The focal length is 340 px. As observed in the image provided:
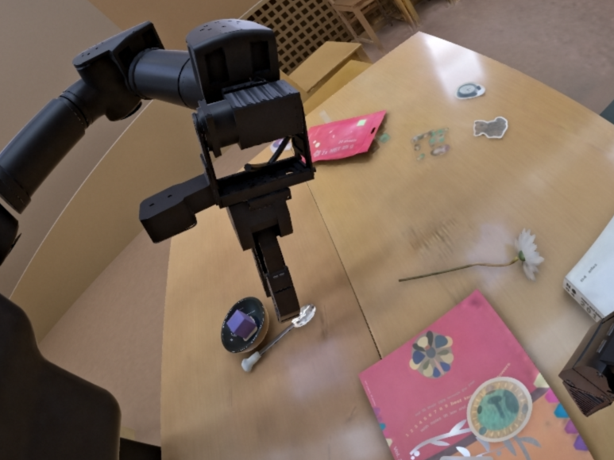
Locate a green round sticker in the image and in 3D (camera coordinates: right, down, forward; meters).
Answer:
(505, 406), at (0.185, 0.161, 0.245)

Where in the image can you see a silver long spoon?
[304, 315]

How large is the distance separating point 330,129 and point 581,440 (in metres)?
0.672

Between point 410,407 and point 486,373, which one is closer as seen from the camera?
point 486,373

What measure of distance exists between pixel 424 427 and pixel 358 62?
1.529 m

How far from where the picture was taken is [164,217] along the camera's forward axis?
0.280 m

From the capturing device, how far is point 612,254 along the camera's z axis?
9.22 inches

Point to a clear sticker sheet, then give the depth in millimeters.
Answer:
[430, 140], 515 millimeters

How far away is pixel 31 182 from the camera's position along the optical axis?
1.186 feet

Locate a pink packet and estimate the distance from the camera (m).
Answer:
(337, 139), 0.651 m

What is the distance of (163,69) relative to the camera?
1.173ft

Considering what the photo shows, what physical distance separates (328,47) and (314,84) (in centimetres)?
39.7

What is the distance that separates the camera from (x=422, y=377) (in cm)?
31.2

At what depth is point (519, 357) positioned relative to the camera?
26.4cm

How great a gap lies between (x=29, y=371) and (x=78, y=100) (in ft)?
1.275

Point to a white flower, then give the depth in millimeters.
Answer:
[523,250], 312 millimeters

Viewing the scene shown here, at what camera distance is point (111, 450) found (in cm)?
29.6

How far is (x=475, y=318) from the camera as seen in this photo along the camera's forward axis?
0.314m

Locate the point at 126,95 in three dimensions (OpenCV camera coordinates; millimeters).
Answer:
(-276, -209, 441)

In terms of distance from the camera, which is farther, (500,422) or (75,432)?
(75,432)

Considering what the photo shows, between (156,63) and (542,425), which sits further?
(156,63)

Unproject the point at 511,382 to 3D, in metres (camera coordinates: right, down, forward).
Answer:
(0.194, 0.142, 0.254)
